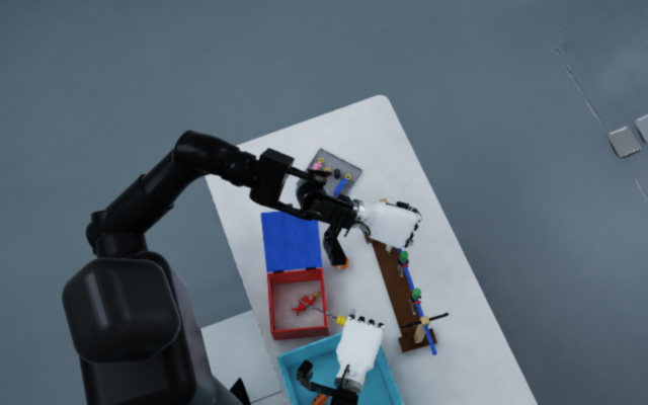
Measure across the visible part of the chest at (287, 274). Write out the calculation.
True span: about 13.0 cm
Opposite edges: (267, 276), (322, 271)
Span in pixels = sqrt((322 - 267)^2 + (276 - 271)^2) = 55 px
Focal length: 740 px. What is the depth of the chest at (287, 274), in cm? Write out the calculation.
Distance from the camera = focal length * true span / span in pixels = 740 * 13.0 / 55 = 174.9 cm
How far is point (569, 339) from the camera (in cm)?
245.5
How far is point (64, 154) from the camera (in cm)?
279.1
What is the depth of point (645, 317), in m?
2.474
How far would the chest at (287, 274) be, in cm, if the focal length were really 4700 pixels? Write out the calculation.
Distance from the camera = focal length * true span / span in pixels = 4700 * 13.0 / 55 = 1110.9 cm
